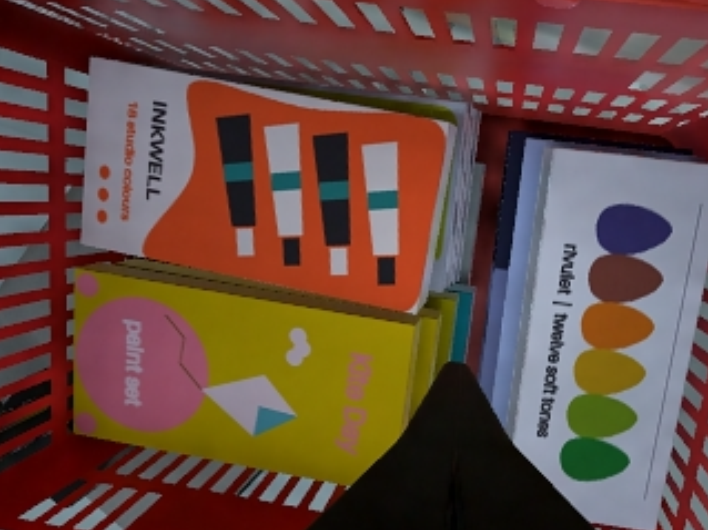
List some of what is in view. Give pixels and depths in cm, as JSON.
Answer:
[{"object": "orange marker box", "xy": [334, 162], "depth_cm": 34.4}]

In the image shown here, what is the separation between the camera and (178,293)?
37.7cm

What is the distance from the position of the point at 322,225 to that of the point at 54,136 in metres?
0.161

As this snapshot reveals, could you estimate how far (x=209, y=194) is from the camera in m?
0.369

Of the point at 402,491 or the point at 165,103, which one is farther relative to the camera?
the point at 165,103

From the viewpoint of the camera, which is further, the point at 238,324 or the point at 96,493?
the point at 96,493

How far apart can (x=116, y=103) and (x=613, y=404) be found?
1.096 ft

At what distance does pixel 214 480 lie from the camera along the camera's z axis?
0.407m

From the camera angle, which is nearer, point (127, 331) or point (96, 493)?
point (127, 331)

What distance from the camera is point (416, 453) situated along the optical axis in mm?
73

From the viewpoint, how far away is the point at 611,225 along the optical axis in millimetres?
293

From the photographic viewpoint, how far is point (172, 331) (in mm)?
383

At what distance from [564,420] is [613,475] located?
0.044 metres

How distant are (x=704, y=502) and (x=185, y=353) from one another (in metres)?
0.310

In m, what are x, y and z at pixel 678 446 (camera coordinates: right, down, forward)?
(0.536, 0.303, 0.885)

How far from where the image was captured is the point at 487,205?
422mm

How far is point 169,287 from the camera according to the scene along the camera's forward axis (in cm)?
37.8

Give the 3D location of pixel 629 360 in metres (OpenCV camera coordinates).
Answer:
(0.152, 0.053, 0.301)
